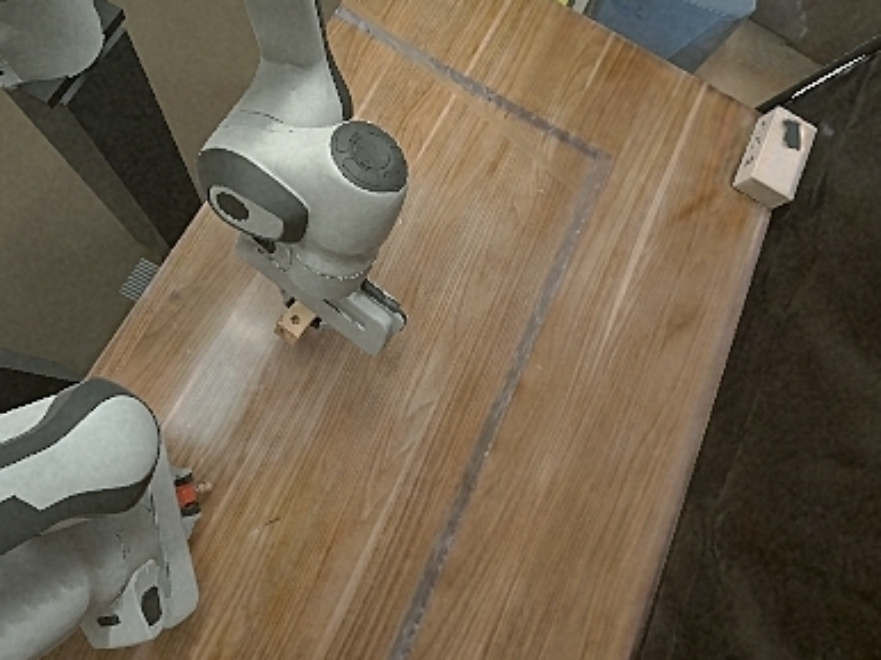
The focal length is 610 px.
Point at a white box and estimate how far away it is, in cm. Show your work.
Position in the image: (779, 138)
Edge pixels: (758, 202), (792, 114)
Apparent size = sqrt((792 - 758)^2 + (202 - 114)^2) = 94 px
Physical size: about 14.8 cm
Distance = focal length * physical size / apparent size = 610 * 14.8 / 94 = 96.0 cm
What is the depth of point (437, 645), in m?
0.71
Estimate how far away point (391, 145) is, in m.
0.50
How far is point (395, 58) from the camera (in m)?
0.91
